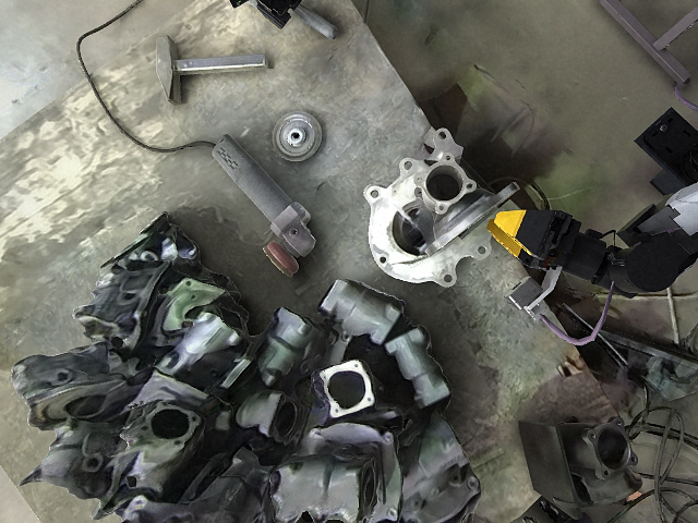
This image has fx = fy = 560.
<question>70 cm — is point <223, 154> closer than that to the camera? Return a boolean.</question>
<answer>false</answer>
<question>Measure the straight-line distance from the dark metal casting @ <63, 386> to point <654, 207>. Give it in centimetres.</question>
<answer>87.6 cm</answer>
<question>Out of point <680, 269> and the dark metal casting @ <63, 386>, which is closer in?</question>
<answer>point <680, 269></answer>
